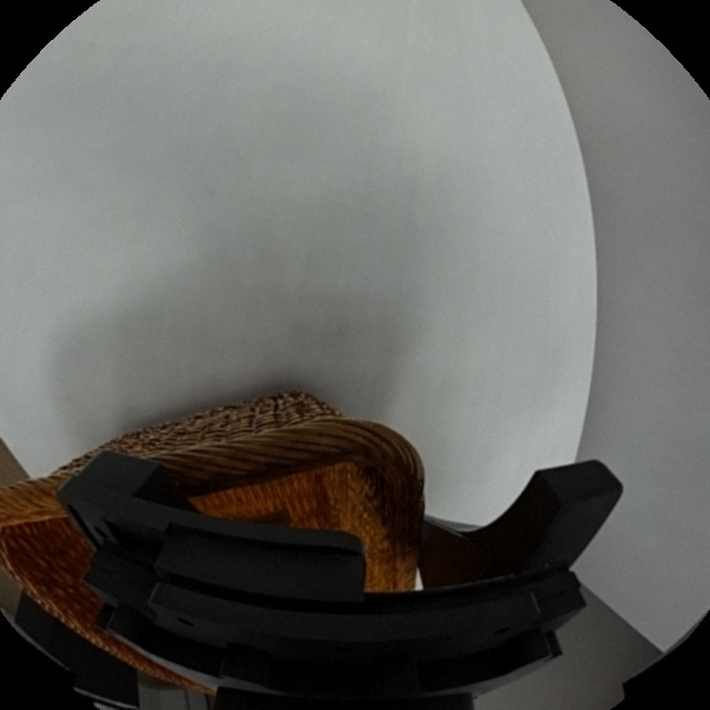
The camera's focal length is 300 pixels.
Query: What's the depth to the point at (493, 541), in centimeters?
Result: I'd say 6.0 centimeters.
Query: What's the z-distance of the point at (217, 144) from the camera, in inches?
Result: 4.5 inches, roughly.
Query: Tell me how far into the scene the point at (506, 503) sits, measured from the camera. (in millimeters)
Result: About 344 millimeters.
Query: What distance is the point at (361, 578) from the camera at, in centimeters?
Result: That's 3.1 centimeters.
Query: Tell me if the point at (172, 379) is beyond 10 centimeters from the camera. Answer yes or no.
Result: yes
